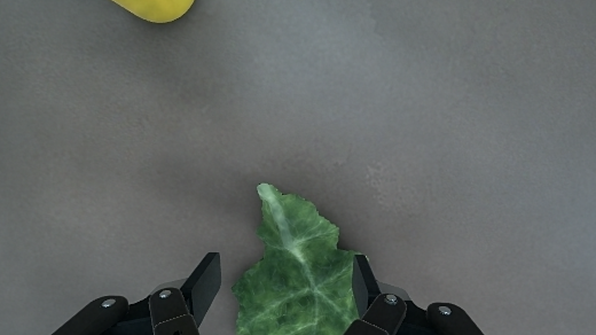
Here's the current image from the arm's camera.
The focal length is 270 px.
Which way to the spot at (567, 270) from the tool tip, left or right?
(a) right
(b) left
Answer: a
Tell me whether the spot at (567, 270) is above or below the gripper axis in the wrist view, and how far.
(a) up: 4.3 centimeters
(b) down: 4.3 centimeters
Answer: b
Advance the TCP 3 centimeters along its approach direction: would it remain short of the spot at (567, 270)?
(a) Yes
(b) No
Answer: a
